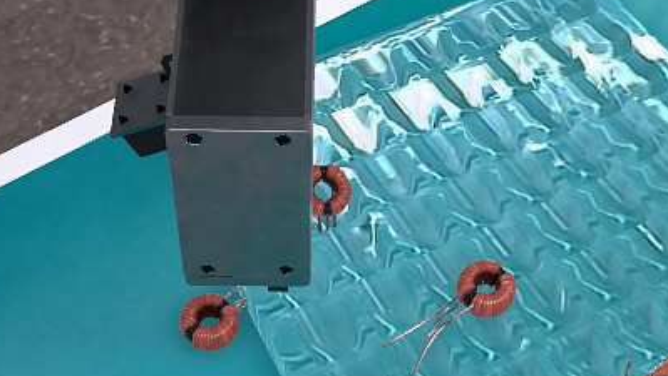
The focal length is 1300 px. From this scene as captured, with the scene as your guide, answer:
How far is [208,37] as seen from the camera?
415mm

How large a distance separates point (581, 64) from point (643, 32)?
4.2cm

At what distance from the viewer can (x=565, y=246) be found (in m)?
0.65

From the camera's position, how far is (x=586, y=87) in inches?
27.83

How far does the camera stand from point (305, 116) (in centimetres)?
39.5

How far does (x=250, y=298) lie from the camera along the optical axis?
61.4 cm

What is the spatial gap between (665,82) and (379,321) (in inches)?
8.66

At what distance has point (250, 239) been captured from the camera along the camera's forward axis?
1.423ft

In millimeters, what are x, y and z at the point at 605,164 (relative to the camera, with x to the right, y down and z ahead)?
(140, -12, 670)

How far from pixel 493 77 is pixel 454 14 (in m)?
0.05

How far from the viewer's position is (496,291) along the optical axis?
600 mm

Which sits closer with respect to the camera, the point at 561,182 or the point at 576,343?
the point at 576,343

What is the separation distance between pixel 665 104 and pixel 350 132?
0.17 m

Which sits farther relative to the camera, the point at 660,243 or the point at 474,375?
the point at 660,243

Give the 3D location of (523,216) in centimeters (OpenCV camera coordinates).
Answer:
(9.4, 1.4, 64.3)

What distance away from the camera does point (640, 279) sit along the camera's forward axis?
2.034ft

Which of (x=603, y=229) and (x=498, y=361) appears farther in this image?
(x=603, y=229)
